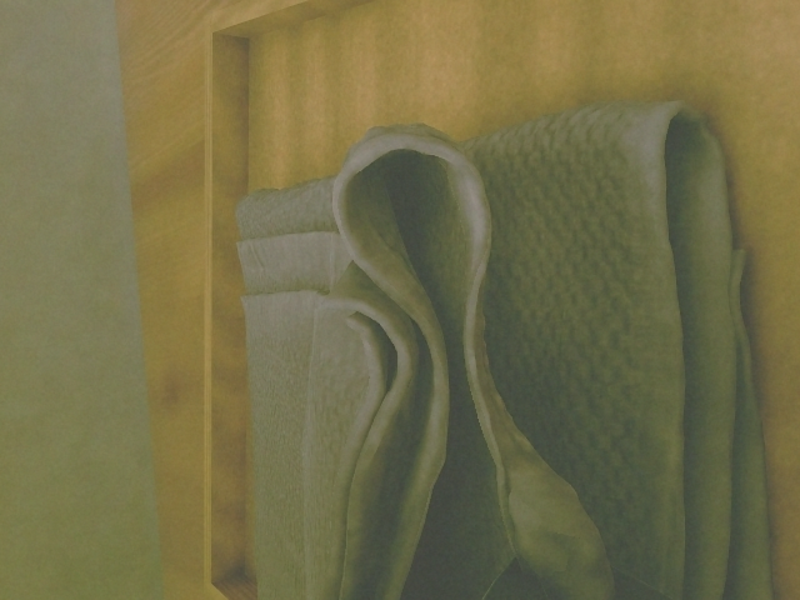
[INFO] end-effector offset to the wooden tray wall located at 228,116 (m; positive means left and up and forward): [+0.096, +0.111, +0.221]
